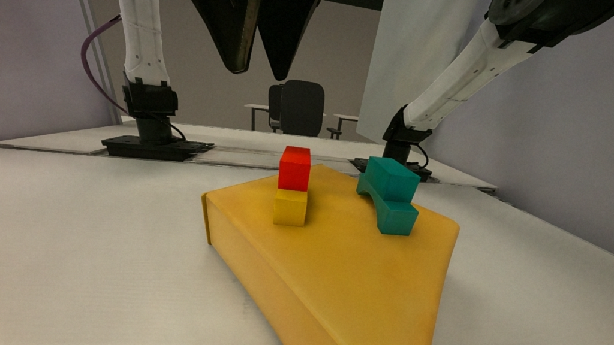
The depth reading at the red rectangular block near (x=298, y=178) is 14.4 centimetres.
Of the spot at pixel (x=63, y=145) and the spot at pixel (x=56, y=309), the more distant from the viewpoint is the spot at pixel (x=63, y=145).
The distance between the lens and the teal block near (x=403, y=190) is 14.8 centimetres.
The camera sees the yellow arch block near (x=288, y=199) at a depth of 13.5 centimetres.
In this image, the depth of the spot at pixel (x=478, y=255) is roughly 23.4 centimetres.
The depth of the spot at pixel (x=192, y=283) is 15.8 centimetres.
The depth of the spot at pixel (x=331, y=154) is 60.2 centimetres.
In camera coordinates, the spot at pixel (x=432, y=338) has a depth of 8.5 centimetres.
